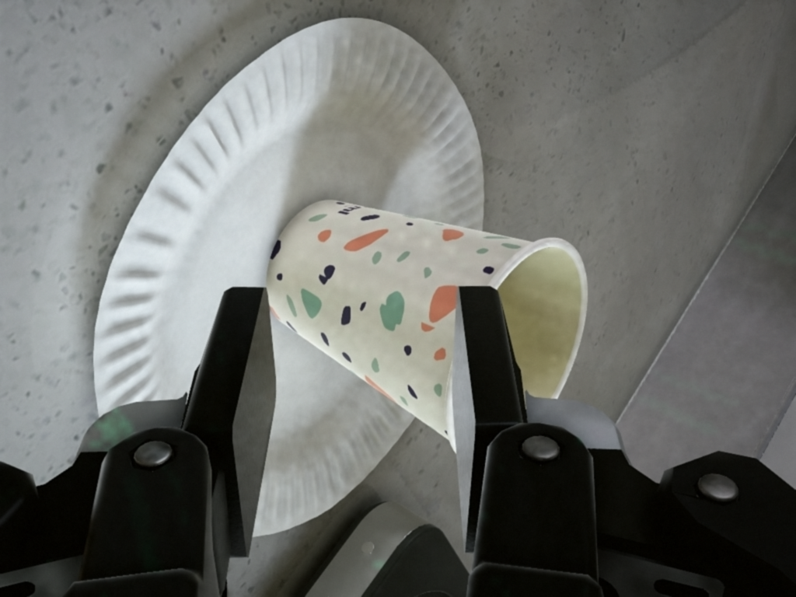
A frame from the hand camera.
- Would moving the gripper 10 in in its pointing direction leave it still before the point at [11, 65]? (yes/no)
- no
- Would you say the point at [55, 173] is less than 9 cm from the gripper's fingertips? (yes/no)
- no
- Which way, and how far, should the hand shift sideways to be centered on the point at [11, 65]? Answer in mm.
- 108 mm left
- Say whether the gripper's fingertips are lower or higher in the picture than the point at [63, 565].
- higher
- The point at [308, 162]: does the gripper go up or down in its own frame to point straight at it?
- down
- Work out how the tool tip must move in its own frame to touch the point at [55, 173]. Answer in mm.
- 104 mm left; 33 mm down; 148 mm forward
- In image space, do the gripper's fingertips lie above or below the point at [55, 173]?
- below
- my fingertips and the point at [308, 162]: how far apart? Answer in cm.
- 24.0 cm
